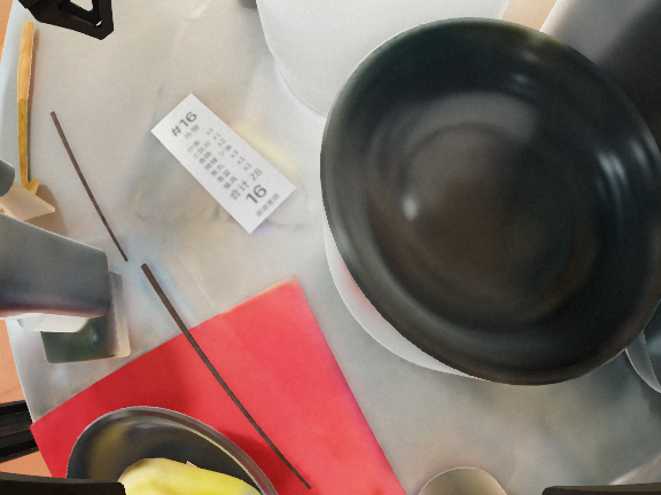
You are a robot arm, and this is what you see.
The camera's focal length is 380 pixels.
[request] Need depth of the thin dark chopstick at column 201, row 355 from the camera.
A: 47.0in
B: 11.8in
C: 29.7in
D: 18.7in
[reply] B: 11.8in
[request] Length of the straight line joining the thin dark chopstick at column 201, row 355 and the white paper order slip at column 216, row 152?
A: 15.9in
B: 7.2in
[reply] B: 7.2in
[request] The point at column 305, row 20 vs the white paper order slip at column 216, row 152, which is nearer the lens?
A: the point at column 305, row 20
B: the white paper order slip at column 216, row 152
[reply] A: the point at column 305, row 20
[request] Estimate the distance from the camera to the point at column 449, row 130.
A: 9.1in
B: 20.3in
C: 13.6in
D: 30.2in
[reply] A: 9.1in
[request] Figure out the depth difference between the point at column 91, row 258 and the closer point at column 265, row 479
A: 1.7in
B: 2.5in
[reply] B: 2.5in
[request] Report the depth value at the point at column 62, row 444.
A: 11.4in
B: 39.1in
C: 21.1in
[reply] A: 11.4in
[request] How far away does the point at column 656, row 226 sit from the point where this was shot?
A: 6.3in
B: 9.6in
[reply] A: 6.3in
[request] Along the viewing direction, how far away is the point at column 475, row 254?
A: 8.4in
B: 13.2in
[reply] A: 8.4in
